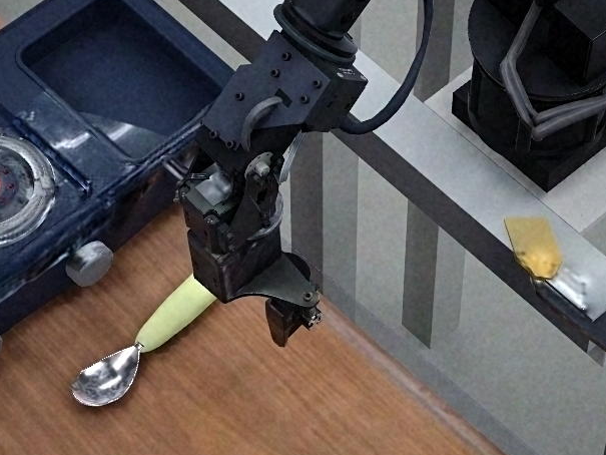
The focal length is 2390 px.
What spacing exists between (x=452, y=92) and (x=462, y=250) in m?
0.645

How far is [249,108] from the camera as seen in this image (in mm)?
1243

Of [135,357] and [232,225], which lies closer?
[232,225]

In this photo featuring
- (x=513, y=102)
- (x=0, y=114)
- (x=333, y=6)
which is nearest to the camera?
(x=333, y=6)

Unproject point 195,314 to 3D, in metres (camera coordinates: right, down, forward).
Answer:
(-0.065, 0.053, 1.453)

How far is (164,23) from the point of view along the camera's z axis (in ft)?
5.034

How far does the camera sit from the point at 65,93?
1.540 meters

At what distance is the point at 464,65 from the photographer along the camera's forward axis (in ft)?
6.387

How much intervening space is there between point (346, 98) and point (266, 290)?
0.510ft

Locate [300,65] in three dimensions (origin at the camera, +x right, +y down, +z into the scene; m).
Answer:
(-0.001, -0.083, 1.226)

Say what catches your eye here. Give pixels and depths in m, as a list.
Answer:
- spoon (86, 387): 1.430 m

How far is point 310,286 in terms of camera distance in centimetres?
134.2

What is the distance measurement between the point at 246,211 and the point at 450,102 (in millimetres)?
311

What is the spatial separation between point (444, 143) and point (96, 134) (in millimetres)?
225

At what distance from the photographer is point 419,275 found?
2.210 meters

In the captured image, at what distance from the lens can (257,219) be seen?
4.235ft

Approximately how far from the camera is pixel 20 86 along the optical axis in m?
1.506

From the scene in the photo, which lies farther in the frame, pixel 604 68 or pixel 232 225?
pixel 604 68
